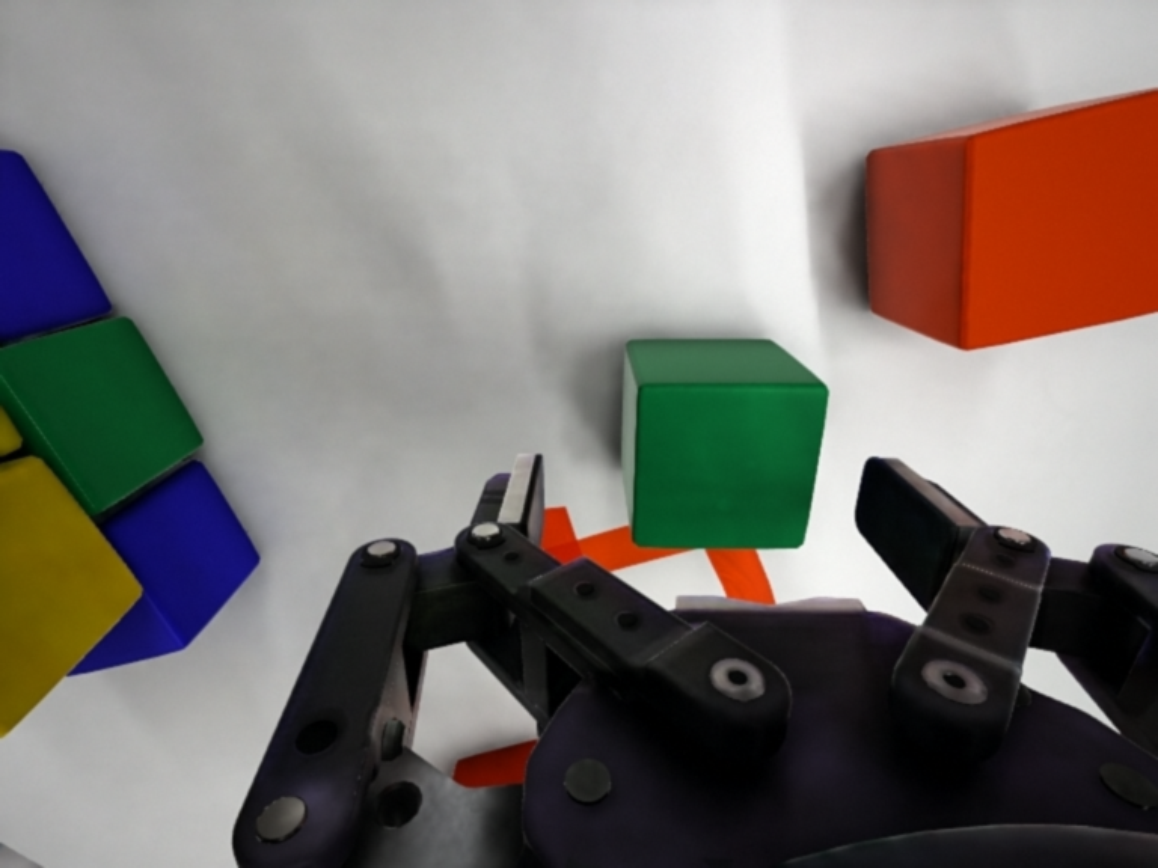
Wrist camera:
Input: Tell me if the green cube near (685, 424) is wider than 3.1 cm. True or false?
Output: true
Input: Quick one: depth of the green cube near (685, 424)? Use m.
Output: 0.151 m
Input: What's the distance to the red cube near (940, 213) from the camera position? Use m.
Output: 0.139 m
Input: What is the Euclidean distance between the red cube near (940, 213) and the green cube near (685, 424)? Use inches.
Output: 3.1 in
